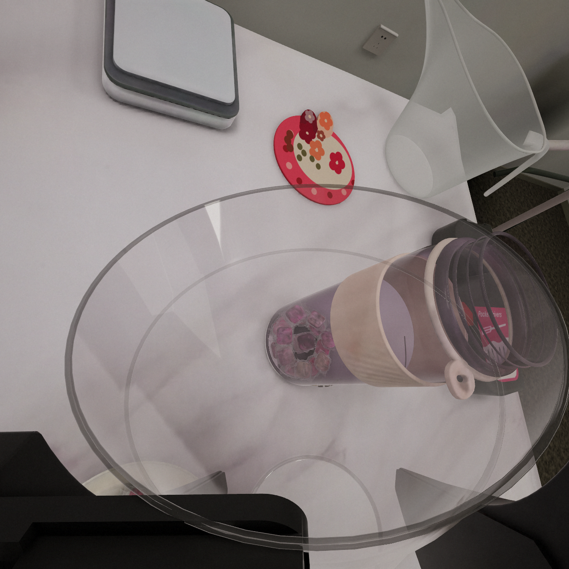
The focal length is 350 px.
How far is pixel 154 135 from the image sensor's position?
312 mm

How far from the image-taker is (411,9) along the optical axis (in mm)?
1262

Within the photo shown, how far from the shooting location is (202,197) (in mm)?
320

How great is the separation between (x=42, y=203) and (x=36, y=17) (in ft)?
0.546

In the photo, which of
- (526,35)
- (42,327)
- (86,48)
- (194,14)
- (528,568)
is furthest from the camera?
(526,35)

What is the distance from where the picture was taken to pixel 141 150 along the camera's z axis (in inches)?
11.87

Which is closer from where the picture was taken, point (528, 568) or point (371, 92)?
point (528, 568)

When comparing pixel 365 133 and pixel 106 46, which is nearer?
pixel 106 46

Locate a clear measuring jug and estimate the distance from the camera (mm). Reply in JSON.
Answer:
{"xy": [472, 101], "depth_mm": 338}

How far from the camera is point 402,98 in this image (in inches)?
21.48

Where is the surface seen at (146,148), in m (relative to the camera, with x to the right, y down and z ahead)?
(-0.121, -0.119, 0.304)

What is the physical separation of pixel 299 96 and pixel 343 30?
116.9 cm

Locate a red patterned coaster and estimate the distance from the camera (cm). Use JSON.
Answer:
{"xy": [301, 143], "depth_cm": 40.0}

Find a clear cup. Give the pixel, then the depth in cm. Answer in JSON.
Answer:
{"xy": [178, 350], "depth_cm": 9.9}

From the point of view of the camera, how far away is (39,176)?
10.06 inches

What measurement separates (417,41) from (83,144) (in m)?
1.575

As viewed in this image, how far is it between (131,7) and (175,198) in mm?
169

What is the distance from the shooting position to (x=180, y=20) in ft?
1.067

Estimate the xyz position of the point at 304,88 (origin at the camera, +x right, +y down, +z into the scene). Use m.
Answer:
(0.025, -0.245, 0.433)

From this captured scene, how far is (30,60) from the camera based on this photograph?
0.897 feet
